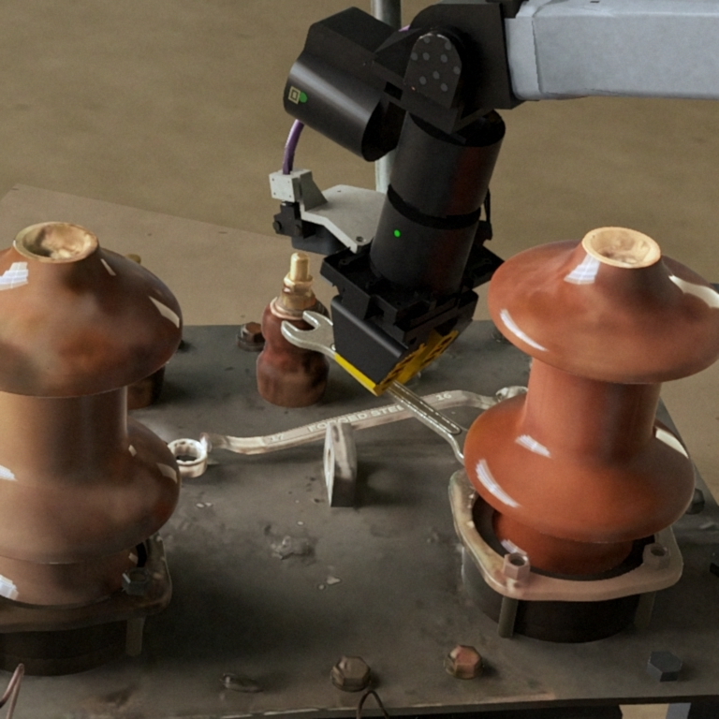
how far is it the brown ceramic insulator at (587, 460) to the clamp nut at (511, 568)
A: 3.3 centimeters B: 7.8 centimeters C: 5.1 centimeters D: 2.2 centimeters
B
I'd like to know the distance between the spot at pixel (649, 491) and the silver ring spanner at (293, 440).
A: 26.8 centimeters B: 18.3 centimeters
A
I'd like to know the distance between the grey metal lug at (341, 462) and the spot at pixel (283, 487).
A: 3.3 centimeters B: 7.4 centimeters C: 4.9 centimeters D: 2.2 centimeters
C
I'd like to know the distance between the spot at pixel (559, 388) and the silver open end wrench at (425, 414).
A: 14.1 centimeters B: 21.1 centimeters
A
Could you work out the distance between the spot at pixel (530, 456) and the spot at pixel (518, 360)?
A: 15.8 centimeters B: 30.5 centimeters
B
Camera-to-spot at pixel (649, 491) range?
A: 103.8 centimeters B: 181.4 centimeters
A
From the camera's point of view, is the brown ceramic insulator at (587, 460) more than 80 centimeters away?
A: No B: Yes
B
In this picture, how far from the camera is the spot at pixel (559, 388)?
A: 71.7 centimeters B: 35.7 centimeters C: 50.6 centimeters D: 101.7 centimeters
D
